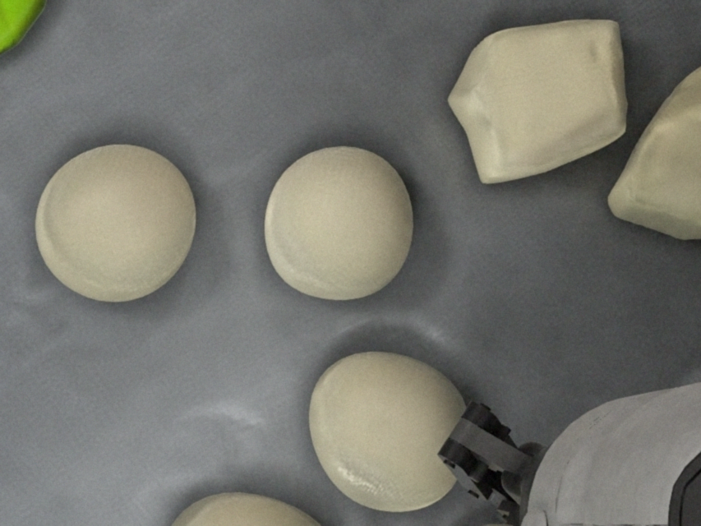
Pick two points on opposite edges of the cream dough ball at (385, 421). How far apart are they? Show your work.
Actual size ≈ 6.4 cm
Edges: (375, 508), (394, 353)
Size in the image = √((394 − 375)² + (508 − 353)²) = 156 px
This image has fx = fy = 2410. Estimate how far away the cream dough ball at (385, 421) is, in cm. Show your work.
Distance from the camera = focal length × actual size / size in the image = 2410 × 6.4 / 156 = 98.9 cm
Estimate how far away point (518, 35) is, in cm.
100.0
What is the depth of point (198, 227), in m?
1.00
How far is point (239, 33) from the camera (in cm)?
101.3
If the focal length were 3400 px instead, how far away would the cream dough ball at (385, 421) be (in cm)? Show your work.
Distance from the camera = focal length × actual size / size in the image = 3400 × 6.4 / 156 = 139.5 cm
